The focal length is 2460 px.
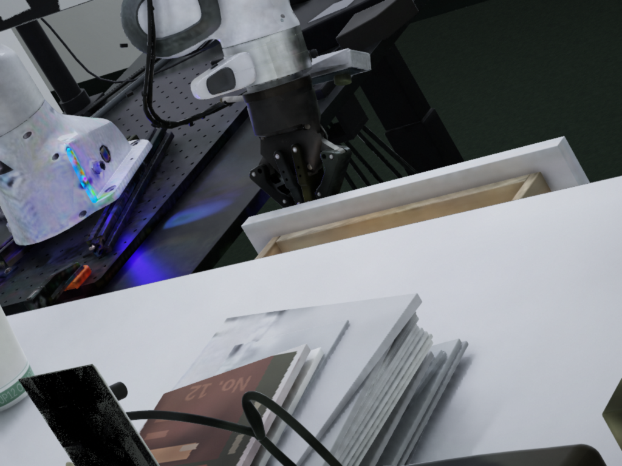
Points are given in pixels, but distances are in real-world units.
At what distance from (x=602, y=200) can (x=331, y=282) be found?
284 mm

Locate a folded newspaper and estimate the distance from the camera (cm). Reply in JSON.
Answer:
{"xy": [344, 417], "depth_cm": 179.2}

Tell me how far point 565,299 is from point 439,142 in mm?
1722

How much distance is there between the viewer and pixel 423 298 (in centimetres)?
212.0

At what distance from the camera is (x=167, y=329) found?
2359 mm

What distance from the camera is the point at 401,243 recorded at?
2.25m

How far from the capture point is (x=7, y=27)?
146.4 centimetres

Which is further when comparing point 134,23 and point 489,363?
point 134,23

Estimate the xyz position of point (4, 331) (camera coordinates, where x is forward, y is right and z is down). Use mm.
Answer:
(2377, -296, 95)

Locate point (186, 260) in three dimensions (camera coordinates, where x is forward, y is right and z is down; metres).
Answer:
(2.850, -0.144, 0.031)

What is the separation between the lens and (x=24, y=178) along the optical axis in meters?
3.00

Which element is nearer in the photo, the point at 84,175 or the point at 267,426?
the point at 267,426

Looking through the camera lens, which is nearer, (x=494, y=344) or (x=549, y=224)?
(x=494, y=344)

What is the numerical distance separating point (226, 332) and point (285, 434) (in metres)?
0.23

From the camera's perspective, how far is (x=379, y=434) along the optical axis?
73.32 inches

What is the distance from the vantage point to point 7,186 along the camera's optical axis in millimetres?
3018

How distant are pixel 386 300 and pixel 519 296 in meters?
0.16

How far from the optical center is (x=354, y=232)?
2570 millimetres
